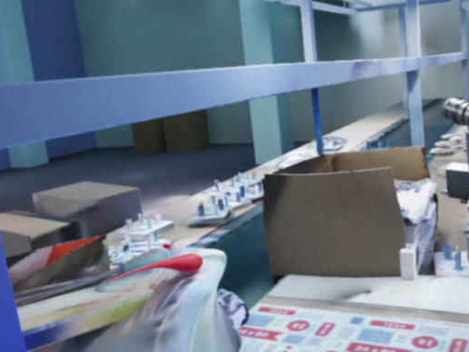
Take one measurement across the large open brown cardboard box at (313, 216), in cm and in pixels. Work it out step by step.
Real size ≈ 30.6 cm
Opposite edges: (263, 220), (401, 211)
Size in pixels = √((401 − 263)² + (220 − 211)²) = 138 px
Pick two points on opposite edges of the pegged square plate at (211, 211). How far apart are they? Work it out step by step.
Real size ≈ 13.9 cm
Opposite edges: (192, 213), (232, 210)
Size in pixels = √((232 − 192)² + (213 − 210)²) = 40 px
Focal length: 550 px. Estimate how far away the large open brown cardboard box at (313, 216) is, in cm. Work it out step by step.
Depth = focal length × real size / size in pixels = 550 × 30.6 / 138 = 122.0 cm
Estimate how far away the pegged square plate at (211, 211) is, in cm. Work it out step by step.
Depth = focal length × real size / size in pixels = 550 × 13.9 / 40 = 191.1 cm
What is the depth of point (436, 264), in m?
1.257
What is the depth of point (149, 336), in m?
0.662
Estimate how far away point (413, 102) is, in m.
2.325
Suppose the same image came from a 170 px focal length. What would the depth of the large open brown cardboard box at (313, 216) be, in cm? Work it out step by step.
Depth = focal length × real size / size in pixels = 170 × 30.6 / 138 = 37.7 cm
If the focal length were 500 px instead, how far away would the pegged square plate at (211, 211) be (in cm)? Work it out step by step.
Depth = focal length × real size / size in pixels = 500 × 13.9 / 40 = 173.8 cm
